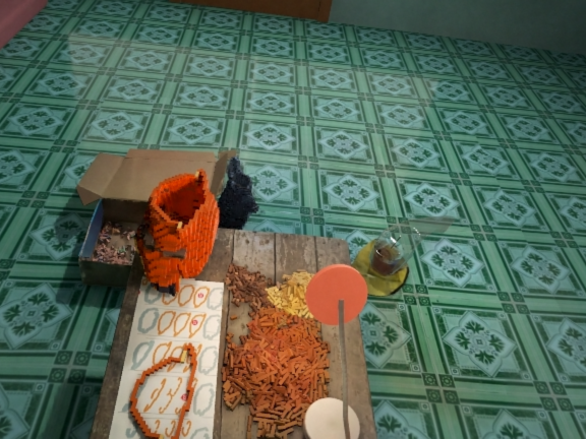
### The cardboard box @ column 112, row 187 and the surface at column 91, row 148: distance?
around 0.37 m

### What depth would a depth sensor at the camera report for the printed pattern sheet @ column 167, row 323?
around 0.99 m

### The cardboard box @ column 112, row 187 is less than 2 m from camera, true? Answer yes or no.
yes

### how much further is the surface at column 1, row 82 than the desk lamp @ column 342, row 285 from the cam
around 1.43 m

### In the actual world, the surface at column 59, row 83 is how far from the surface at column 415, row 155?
around 1.60 m

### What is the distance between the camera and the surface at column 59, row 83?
around 2.20 m

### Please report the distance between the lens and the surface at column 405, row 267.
around 1.64 m

